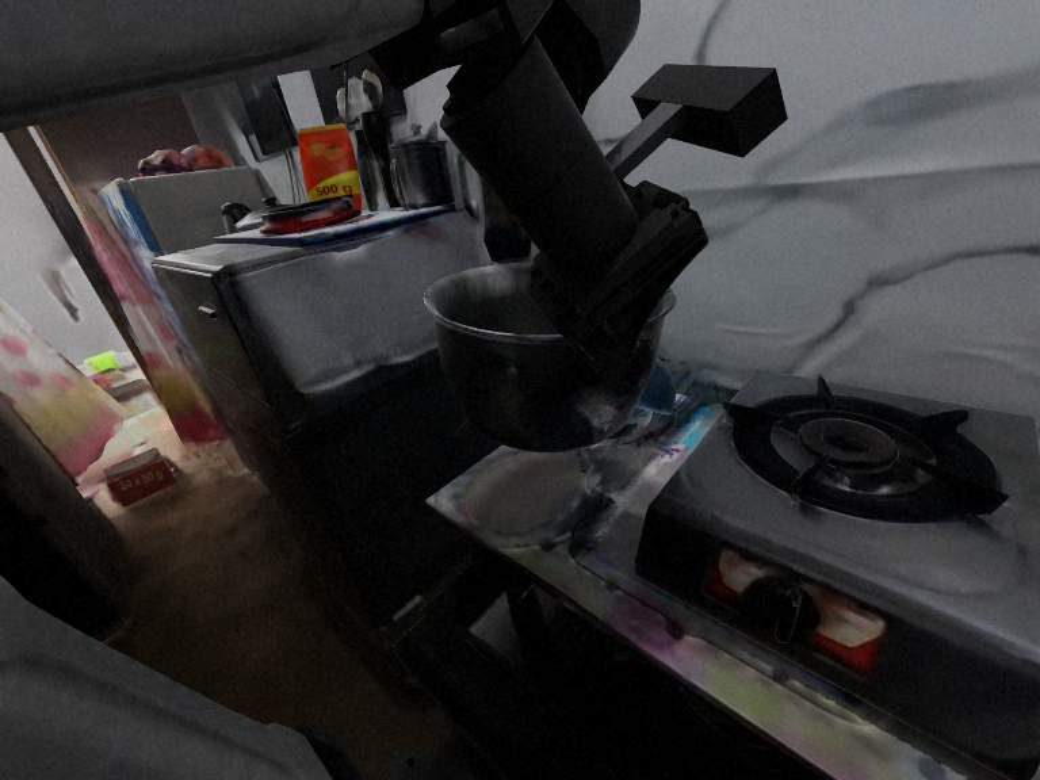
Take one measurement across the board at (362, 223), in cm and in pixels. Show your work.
Real size ~ 39.9 cm
Edges: (248, 243), (456, 207)
Size in the image = sqrt((456 - 248)**2 + (243 - 207)**2) = 211 px
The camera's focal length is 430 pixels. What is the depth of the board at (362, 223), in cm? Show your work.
Depth = focal length * real size / size in the image = 430 * 39.9 / 211 = 81.3 cm
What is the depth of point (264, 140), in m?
1.406
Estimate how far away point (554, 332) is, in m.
0.504
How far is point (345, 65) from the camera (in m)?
0.922
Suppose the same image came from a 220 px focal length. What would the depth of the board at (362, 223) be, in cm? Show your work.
Depth = focal length * real size / size in the image = 220 * 39.9 / 211 = 41.6 cm
